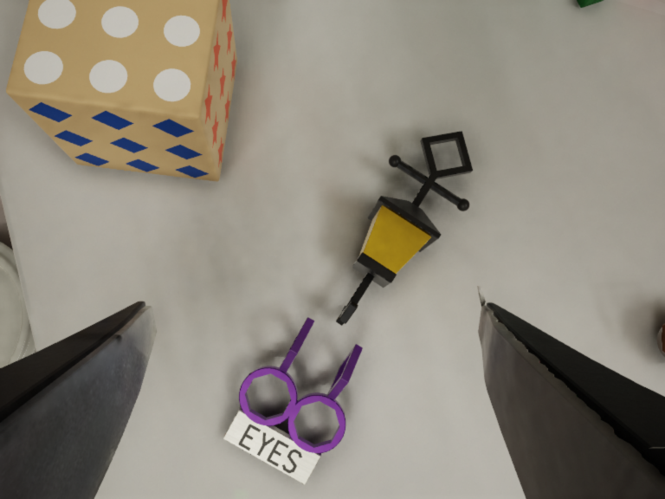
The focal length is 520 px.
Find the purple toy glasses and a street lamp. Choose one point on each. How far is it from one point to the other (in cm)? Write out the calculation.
Purple toy glasses: pixel (250, 431), depth ≈ 18.5 cm
Street lamp: pixel (405, 227), depth ≈ 18.9 cm
Gap in the image plane ≈ 9.2 cm
Depth gap = 18.9 − 18.5 = 0.4 cm
Straight-line distance = √(gap in the image plane² + depth gap²) = √(9.2² + 0.4²) = 9.2 cm
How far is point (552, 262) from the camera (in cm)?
21.7
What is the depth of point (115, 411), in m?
0.104
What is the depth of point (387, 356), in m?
0.201
